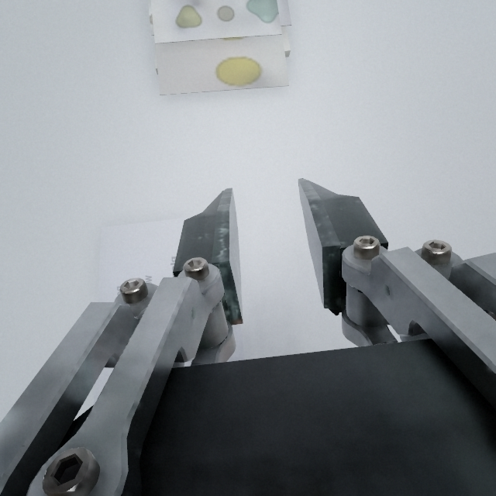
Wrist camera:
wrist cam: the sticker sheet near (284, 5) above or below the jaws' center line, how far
6.4 cm up.

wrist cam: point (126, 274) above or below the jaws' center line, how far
5.6 cm down.

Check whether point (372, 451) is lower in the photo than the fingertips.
Yes.

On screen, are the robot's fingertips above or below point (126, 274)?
Above.

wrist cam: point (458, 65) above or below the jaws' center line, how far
3.3 cm up.

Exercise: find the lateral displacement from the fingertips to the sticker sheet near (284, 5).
1.8 cm right.

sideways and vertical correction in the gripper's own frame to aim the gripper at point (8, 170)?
13.4 cm left, 1.2 cm down.

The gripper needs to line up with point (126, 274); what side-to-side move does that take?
6.9 cm left.

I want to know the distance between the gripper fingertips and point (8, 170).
14.9 cm.

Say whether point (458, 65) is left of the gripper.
No.

